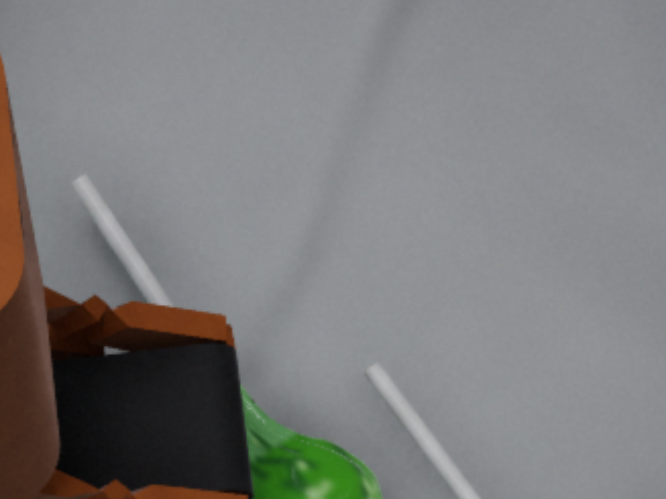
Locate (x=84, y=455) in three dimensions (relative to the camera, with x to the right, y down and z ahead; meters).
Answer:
(-0.035, 0.029, 0.594)

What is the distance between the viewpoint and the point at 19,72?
70.9 centimetres

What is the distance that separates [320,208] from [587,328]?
0.049m

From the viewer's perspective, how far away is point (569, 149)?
2.317 ft

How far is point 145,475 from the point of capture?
1.947 feet

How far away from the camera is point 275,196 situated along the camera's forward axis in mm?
703

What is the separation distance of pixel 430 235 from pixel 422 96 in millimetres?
25

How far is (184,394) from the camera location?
1.960 ft

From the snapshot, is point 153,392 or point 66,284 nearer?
point 153,392

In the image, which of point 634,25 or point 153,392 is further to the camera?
point 634,25

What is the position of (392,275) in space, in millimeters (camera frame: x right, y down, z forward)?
(10, 4, 699)

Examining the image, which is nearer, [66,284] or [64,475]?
[64,475]

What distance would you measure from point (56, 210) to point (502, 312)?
3.03 inches

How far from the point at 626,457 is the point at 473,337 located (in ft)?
0.106

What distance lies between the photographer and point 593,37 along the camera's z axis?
0.712m

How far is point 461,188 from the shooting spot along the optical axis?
70.4 cm

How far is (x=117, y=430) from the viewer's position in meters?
0.596

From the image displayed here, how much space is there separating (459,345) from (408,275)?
15mm

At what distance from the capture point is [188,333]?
0.597 m

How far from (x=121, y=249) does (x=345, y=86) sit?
58 mm

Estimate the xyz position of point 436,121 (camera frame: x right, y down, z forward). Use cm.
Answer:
(1.8, -2.2, 70.7)
